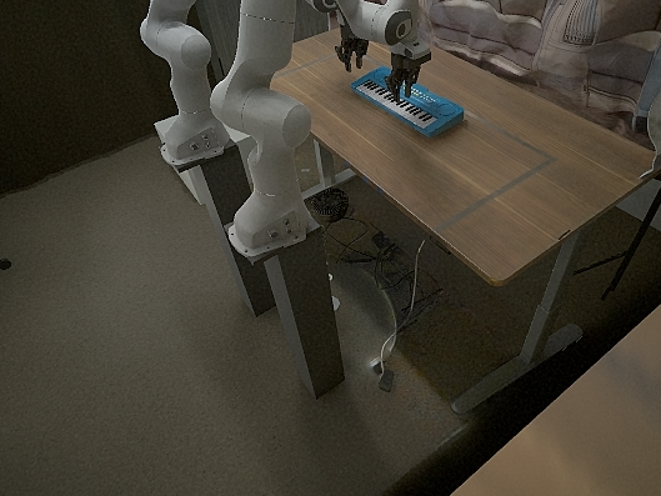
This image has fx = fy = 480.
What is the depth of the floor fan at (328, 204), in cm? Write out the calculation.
True size: about 20.2 cm
Edge pixels: (311, 204), (348, 204)
Size in the image = 348 - 311 = 37 px
Distance from the camera = focal length * true size / size in the image = 480 * 20.2 / 37 = 262.1 cm
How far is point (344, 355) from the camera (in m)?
2.008
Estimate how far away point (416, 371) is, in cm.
194.0
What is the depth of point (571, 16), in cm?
142.3
